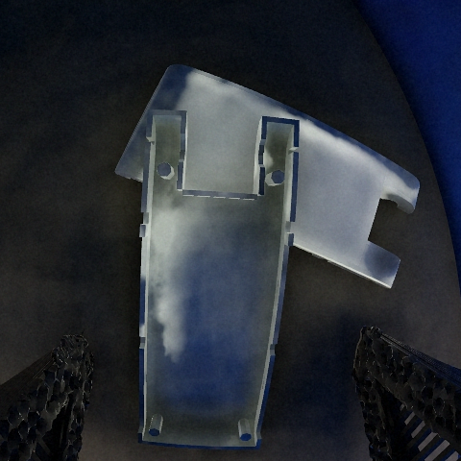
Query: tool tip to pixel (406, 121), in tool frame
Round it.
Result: 8 cm right, 7 cm up, 5 cm forward
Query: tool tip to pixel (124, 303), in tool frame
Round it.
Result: 3 cm left, 1 cm up, 1 cm forward
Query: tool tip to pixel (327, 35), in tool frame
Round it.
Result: 5 cm right, 10 cm up, 6 cm forward
